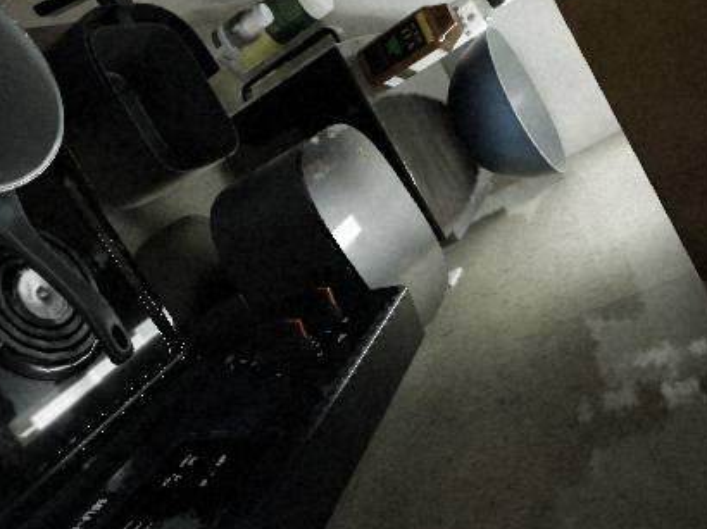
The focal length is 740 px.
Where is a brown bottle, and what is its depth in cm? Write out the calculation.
Position in the image: (399, 43)
Endpoints: (411, 13), (441, 58)
Size in the image = √((441 − 411)² + (58 − 13)²) = 54 px
True size ≈ 7.6 cm
Depth = focal length × true size / size in the image = 740 × 7.6 / 54 = 104.1 cm
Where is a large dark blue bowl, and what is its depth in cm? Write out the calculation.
Position in the image: (487, 121)
Endpoints: (465, 51), (529, 178)
Size in the image = √((529 − 465)² + (178 − 51)²) = 142 px
True size ≈ 24.6 cm
Depth = focal length × true size / size in the image = 740 × 24.6 / 142 = 128.2 cm
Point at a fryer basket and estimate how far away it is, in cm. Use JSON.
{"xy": [169, 107], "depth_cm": 107.3}
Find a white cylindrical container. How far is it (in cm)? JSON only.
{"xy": [233, 37], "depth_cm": 112.2}
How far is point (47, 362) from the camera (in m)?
0.736
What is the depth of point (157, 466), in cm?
54.5
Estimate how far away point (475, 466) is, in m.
0.574
